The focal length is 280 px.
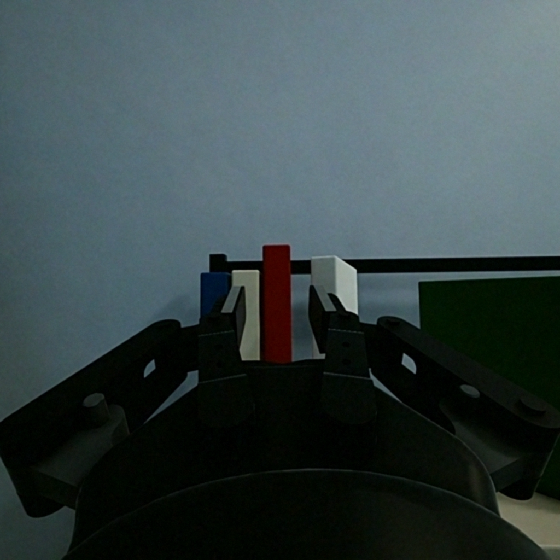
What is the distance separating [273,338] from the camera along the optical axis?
0.223 meters

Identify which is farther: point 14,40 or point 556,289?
point 14,40

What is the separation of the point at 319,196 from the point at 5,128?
538 millimetres

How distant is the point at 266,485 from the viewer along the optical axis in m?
0.027

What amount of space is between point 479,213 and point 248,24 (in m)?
0.488

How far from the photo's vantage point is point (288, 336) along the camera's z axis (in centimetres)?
22.3

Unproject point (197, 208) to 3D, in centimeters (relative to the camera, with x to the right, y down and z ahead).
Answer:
(-13.4, -11.5, 44.6)

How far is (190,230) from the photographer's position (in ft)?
1.458

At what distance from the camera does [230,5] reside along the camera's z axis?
46.3 cm

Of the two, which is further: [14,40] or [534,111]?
[14,40]

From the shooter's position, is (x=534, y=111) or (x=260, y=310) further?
(x=534, y=111)

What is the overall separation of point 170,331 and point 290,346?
0.133 m

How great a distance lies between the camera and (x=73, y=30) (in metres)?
0.469

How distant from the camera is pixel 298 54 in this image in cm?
45.5

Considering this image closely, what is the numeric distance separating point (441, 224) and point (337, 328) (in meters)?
0.415

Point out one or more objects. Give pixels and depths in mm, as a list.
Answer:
- red book (280, 320): 224 mm

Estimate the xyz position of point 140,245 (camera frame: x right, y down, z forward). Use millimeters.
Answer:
(-225, -56, 445)

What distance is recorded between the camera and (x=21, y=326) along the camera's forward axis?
444 mm
